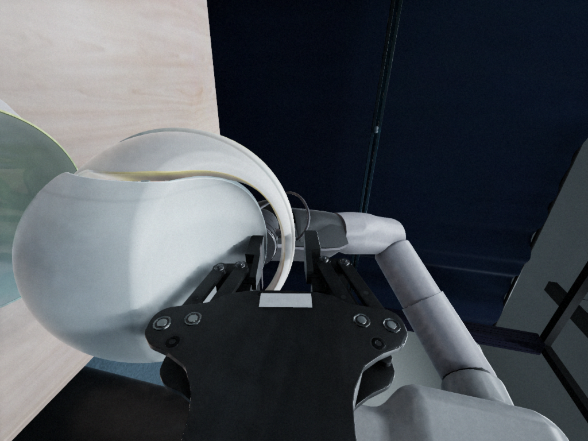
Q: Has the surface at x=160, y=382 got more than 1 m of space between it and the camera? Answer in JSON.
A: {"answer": true}
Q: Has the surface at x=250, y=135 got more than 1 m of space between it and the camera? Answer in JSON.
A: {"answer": true}
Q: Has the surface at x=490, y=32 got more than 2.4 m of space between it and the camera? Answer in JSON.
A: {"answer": false}
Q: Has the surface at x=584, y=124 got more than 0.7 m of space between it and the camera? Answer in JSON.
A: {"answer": true}
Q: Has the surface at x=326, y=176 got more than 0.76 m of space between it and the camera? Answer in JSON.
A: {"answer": true}
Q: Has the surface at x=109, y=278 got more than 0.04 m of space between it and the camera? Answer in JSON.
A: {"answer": true}
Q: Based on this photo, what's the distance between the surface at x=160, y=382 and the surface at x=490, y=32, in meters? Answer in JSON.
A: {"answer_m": 2.48}
